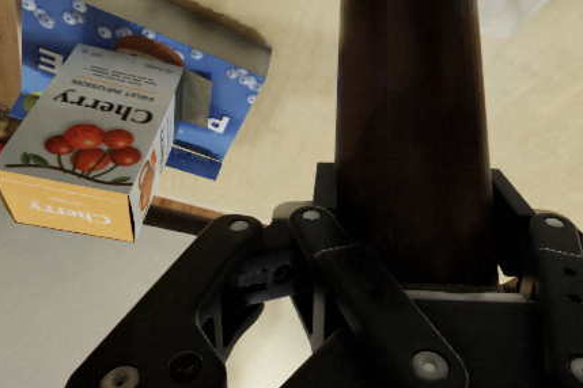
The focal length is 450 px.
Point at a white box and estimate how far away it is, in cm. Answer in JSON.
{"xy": [106, 102], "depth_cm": 34.0}
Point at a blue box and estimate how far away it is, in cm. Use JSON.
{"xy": [57, 0], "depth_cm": 34.4}
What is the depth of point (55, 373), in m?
1.495
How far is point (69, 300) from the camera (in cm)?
164.3
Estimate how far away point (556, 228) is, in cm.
12.1
